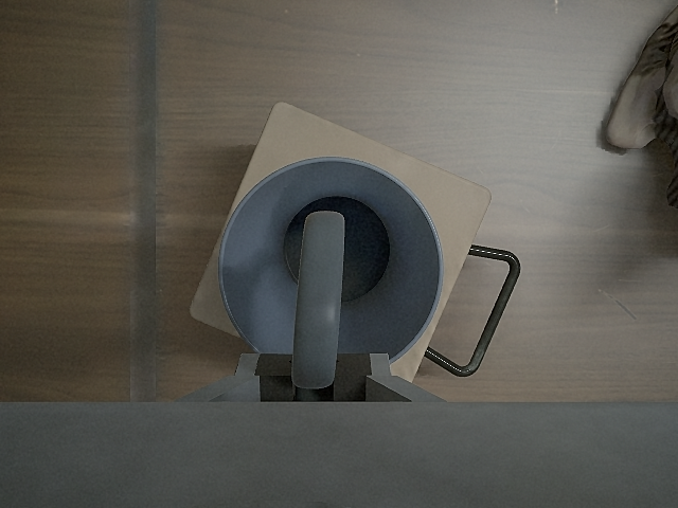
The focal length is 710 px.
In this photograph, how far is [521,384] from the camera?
565 mm

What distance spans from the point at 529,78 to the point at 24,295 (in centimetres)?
43.4

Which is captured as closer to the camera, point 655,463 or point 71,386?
point 655,463

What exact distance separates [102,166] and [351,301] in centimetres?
24.7

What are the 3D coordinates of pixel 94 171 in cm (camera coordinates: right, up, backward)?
(-19.3, 6.5, -56.0)

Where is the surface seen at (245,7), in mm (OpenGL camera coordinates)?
(-73, 192, -551)

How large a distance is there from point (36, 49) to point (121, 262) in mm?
180

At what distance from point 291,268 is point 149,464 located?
0.329 metres

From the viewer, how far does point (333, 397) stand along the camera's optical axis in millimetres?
183

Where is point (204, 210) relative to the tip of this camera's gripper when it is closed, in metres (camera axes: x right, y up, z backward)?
(-0.100, 0.068, -0.366)

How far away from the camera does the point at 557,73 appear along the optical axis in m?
0.552

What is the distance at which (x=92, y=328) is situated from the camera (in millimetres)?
566

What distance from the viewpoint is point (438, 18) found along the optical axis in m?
0.550

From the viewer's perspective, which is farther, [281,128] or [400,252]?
[281,128]

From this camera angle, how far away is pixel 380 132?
55.6 cm

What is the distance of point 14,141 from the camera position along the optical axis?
0.559 m

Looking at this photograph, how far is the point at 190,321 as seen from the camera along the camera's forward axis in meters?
0.565

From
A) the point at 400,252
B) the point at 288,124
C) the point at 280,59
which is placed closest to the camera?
the point at 400,252

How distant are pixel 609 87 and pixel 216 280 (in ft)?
1.113

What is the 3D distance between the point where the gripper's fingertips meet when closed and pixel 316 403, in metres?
0.055

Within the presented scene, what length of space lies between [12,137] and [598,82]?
461 millimetres

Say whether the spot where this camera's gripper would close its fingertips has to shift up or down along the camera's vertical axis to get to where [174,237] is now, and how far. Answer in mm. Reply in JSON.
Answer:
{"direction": "up", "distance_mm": 47}

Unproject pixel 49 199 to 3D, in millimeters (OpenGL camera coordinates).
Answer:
(-229, 43, -561)

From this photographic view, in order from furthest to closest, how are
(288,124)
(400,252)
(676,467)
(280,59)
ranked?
(280,59) → (288,124) → (400,252) → (676,467)

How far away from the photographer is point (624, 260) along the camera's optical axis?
55.9cm

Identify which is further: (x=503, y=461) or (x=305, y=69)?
(x=305, y=69)

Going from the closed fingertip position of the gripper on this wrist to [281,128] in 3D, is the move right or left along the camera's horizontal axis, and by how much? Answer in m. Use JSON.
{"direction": "left", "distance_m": 0.030}
